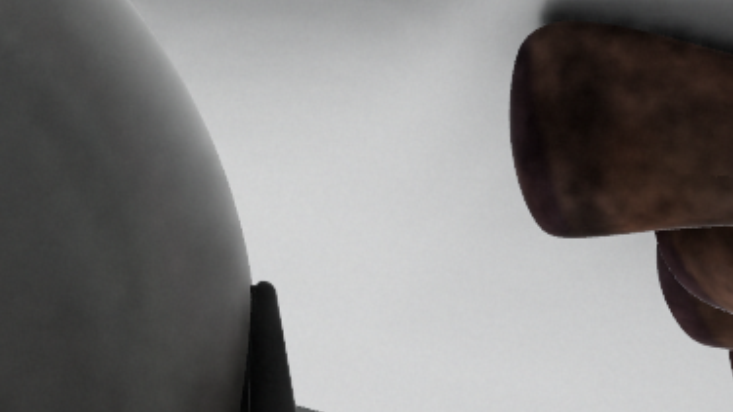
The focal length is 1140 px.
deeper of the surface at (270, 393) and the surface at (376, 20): surface at (376, 20)
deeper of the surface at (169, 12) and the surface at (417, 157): surface at (417, 157)
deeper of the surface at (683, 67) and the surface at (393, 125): surface at (393, 125)
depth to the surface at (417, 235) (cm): 31.9
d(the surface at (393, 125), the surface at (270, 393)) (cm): 14.5
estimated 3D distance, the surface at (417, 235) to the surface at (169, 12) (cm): 11.3
